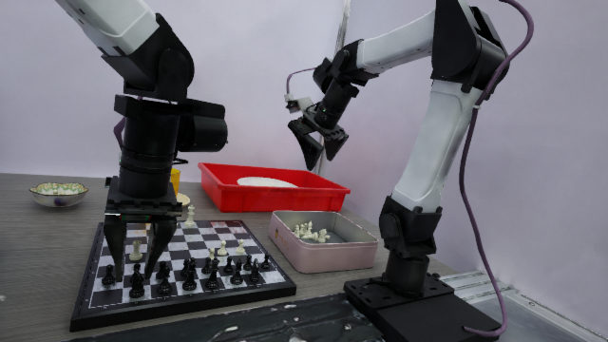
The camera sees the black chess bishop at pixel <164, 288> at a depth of 15.3 inches.
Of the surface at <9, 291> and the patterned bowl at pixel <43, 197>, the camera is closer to the surface at <9, 291>.
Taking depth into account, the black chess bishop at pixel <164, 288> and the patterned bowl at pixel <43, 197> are 16.4 inches apart.
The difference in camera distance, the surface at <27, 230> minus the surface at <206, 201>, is -12.8 inches.
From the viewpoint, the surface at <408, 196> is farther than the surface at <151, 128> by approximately 4.9 inches.
